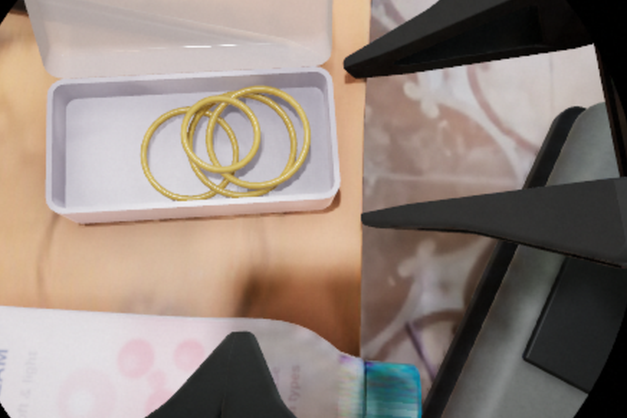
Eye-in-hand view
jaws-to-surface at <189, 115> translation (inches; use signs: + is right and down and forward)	[-0.8, -0.4, +3.9]
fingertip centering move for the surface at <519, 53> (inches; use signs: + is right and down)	[+3.3, -0.8]
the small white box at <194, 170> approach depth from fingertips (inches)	3.8
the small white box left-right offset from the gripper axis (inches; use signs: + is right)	-0.8
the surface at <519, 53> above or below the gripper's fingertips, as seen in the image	above
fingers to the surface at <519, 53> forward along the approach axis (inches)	5.0
